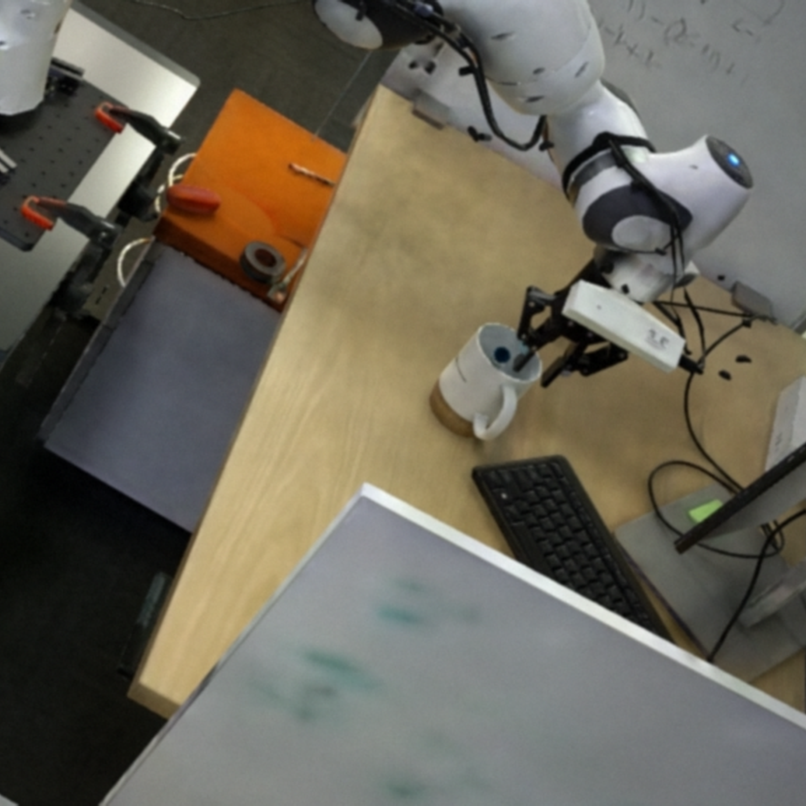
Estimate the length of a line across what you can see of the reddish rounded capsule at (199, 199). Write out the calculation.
True size ≈ 8.5 cm
Opposite edges: (165, 193), (220, 204)
Size in pixels = √((220 - 165)² + (204 - 193)²) = 56 px
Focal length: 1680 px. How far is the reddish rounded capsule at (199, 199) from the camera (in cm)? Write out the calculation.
Depth = focal length × true size / size in pixels = 1680 × 8.5 / 56 = 255.0 cm
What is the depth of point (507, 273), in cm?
223.0
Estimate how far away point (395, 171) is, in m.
2.272
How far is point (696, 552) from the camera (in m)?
2.007
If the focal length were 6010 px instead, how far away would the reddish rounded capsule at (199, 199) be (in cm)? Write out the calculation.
Depth = focal length × true size / size in pixels = 6010 × 8.5 / 56 = 912.2 cm
